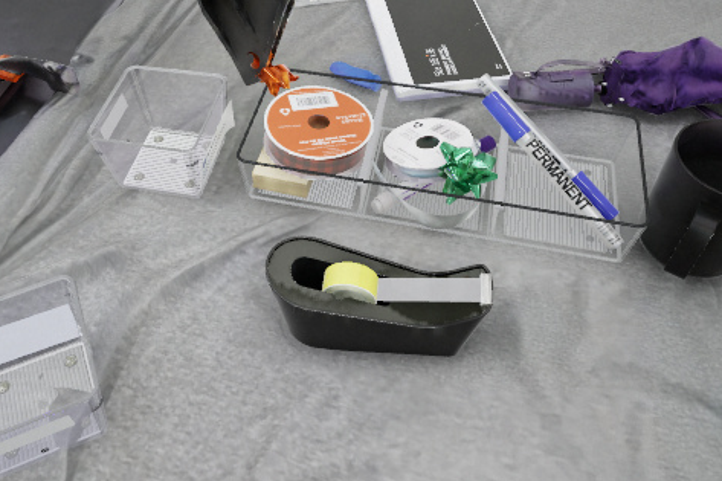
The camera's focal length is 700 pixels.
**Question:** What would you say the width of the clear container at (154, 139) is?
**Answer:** 12.1cm.

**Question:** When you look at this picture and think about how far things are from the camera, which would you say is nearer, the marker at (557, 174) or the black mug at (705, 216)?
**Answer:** The black mug.

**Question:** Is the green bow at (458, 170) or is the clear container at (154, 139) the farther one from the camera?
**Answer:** The clear container.

